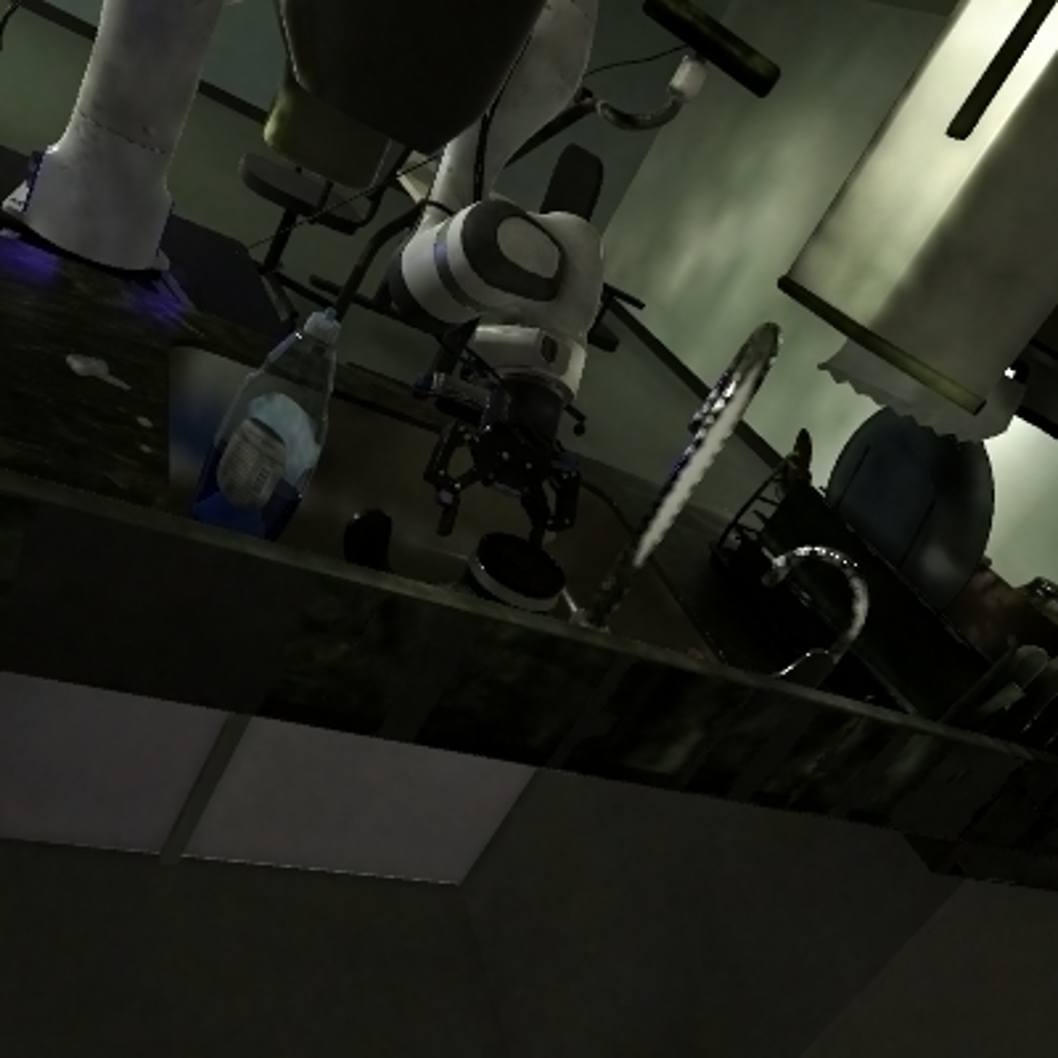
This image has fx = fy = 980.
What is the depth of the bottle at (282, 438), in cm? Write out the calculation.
Physical size ≈ 10.0 cm
Opposite edges: (225, 414), (319, 454)
Apparent size = √((319 − 225)² + (454 − 414)²) = 102 px
Depth = focal length × physical size / apparent size = 980 × 10.0 / 102 = 96.1 cm
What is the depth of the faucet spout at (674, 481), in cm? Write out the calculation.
Physical size ≈ 23.3 cm
Opposite edges: (586, 618), (777, 323)
Apparent size = √((777 − 586)² + (618 − 323)²) = 351 px
Depth = focal length × physical size / apparent size = 980 × 23.3 / 351 = 65.1 cm
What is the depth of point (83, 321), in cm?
85.4
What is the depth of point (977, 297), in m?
0.57
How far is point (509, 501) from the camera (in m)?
1.16
